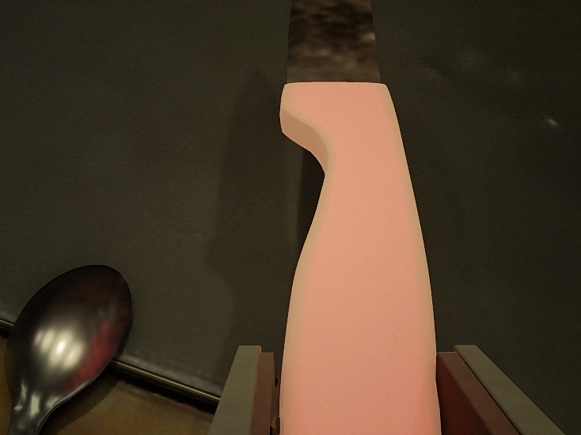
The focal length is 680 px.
Sideways, where's the silver spoon @ (81, 339) compared to the fingertips? (in cm) Answer in JSON. Count left as positive. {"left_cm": 6.3}
How deep is the silver spoon @ (81, 339) relative to the fingertips, in the gripper's pointing direction? (in cm) Answer in JSON. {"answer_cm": 6.6}
